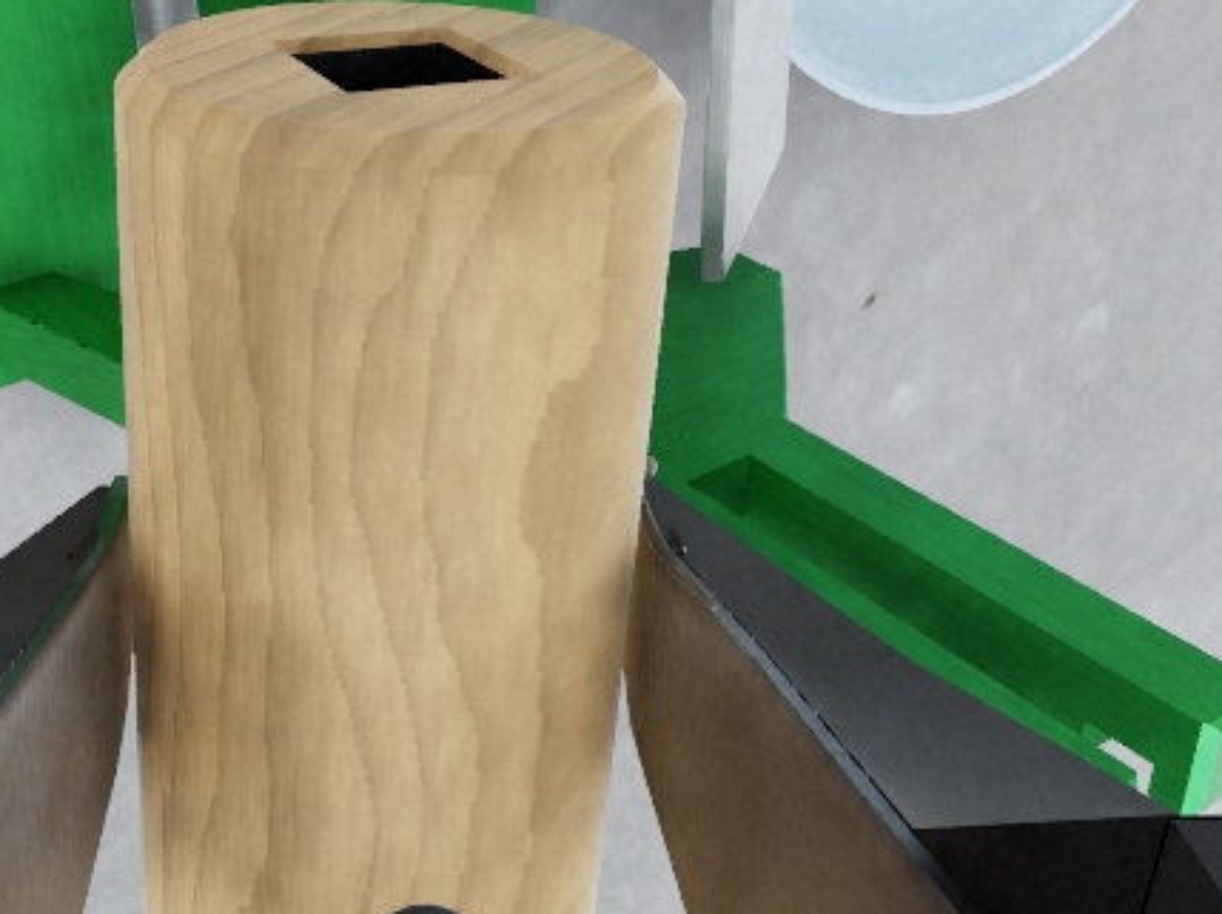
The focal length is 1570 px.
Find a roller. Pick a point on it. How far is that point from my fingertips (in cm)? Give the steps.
Where the fingertips would meet: at (376, 532), depth ≈ 13.7 cm
Roller: at (488, 311), depth ≈ 9.7 cm
Ahead = object depth - fingertip depth = 9.7 - 13.7 = -4.0 cm
Right of the fingertips ≈ 0.7 cm
Down from the fingertips ≈ -1.9 cm
Straight-line distance = √(ahead² + right² + down²) = √((-4.0)² + 0.7² + (-1.9)²) = 4.5 cm
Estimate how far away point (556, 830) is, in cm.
12.0
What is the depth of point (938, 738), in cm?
9.0
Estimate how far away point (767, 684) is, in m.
0.10
